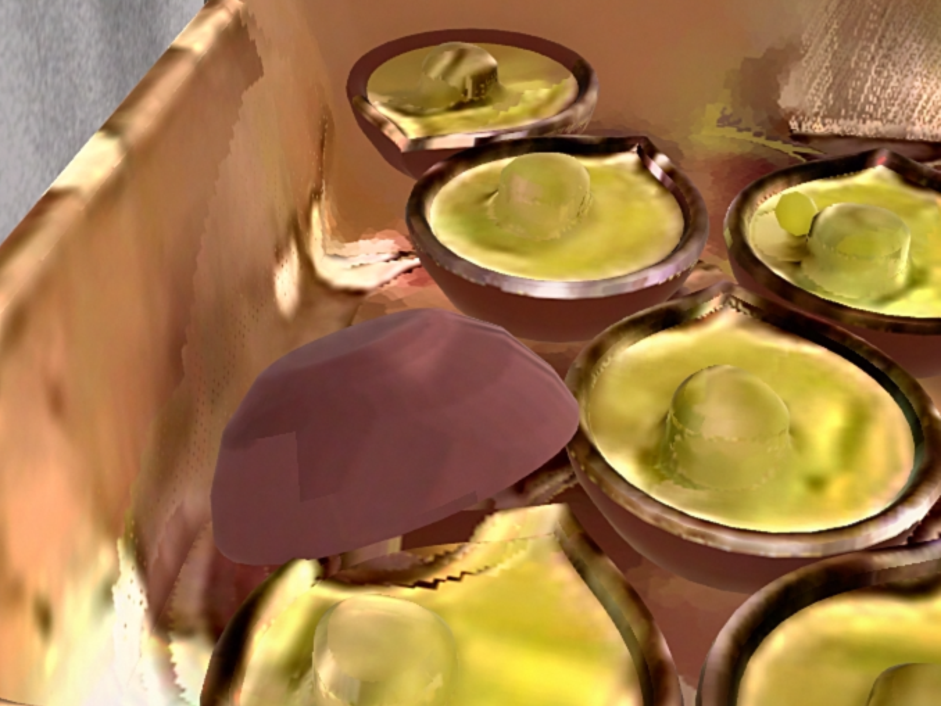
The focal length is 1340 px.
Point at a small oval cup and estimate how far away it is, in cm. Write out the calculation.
Pixel: (558, 233)
Edge pixels: (414, 246), (709, 231)
Apparent size = sqrt((709 - 414)^2 + (246 - 231)^2) = 295 px
True size ≈ 6.6 cm
Depth = focal length * true size / apparent size = 1340 * 6.6 / 295 = 30.0 cm
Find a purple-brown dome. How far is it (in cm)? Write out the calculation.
Pixel: (437, 401)
Edge pixels: (211, 493), (548, 364)
Apparent size = sqrt((548 - 211)^2 + (493 - 364)^2) = 361 px
True size ≈ 6.2 cm
Depth = focal length * true size / apparent size = 1340 * 6.2 / 361 = 23.0 cm
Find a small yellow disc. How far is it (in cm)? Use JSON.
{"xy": [800, 211], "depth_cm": 29.8}
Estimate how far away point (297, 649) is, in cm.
20.4
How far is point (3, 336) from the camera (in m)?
0.21
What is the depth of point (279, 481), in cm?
21.8
